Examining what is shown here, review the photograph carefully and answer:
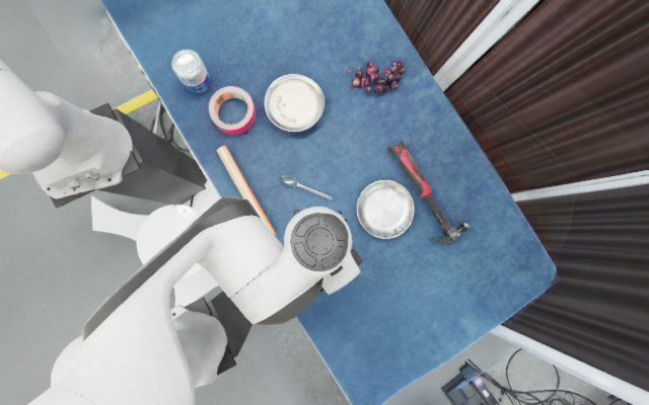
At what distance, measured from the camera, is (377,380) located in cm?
89.4

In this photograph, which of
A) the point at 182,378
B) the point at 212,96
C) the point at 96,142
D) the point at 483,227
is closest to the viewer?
the point at 182,378

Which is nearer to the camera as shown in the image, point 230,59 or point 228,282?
point 228,282

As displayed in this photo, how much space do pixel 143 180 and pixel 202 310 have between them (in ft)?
1.325

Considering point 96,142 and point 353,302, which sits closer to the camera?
point 96,142

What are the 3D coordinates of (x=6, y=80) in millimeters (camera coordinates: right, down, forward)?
(-441, -170, 535)

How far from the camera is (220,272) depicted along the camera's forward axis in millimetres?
473

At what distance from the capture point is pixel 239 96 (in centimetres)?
90.0

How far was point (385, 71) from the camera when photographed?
2.986ft

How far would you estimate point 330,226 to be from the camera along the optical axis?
450 millimetres

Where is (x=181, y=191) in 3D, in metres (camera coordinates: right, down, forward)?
(-0.506, -0.038, 1.360)

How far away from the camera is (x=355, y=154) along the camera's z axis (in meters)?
0.927

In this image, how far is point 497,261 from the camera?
3.058ft

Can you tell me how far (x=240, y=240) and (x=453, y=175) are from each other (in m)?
0.638

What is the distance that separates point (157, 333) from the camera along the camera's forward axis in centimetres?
32.6

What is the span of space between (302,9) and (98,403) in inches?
36.17

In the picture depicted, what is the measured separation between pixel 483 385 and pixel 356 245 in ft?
3.658
